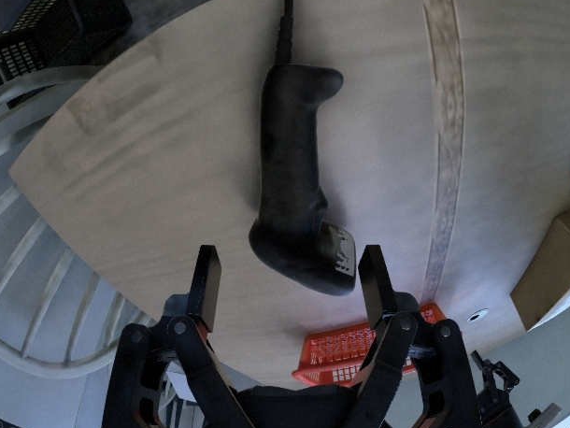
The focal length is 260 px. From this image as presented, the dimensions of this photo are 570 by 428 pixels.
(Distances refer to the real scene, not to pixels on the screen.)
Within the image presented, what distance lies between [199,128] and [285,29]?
0.093 m

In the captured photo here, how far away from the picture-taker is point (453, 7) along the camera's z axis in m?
0.110

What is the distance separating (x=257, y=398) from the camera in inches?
2.81

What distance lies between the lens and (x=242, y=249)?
10.26 inches

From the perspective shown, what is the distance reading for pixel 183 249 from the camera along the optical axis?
261mm

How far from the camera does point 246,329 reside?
1.294ft

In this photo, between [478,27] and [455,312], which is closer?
[478,27]

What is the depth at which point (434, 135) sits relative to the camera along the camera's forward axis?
0.178 meters

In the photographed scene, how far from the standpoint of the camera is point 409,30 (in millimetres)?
127

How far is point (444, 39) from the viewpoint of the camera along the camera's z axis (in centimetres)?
12.7

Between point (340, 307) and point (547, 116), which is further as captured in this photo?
point (340, 307)

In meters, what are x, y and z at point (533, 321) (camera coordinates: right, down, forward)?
(0.468, 0.201, 0.294)

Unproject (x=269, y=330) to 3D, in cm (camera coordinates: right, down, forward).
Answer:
(-2.5, 19.2, 39.6)

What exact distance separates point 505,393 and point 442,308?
7.96 inches

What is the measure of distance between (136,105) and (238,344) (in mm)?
437

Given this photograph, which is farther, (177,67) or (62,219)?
(62,219)

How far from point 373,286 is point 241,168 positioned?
0.135m
